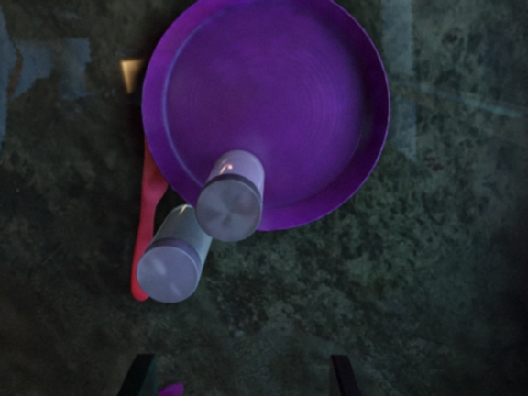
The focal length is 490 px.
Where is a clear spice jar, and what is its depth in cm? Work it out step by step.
Position in the image: (233, 159)
Opposite edges: (214, 165), (263, 178)
Apparent span = √((263 − 214)² + (178 − 165)²) = 51 px
True span ≈ 3.8 cm
Depth = focal length × true span / apparent span = 490 × 3.8 / 51 = 36.5 cm
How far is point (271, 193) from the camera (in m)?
0.402
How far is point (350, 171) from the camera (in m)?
0.389
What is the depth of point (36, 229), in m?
0.423
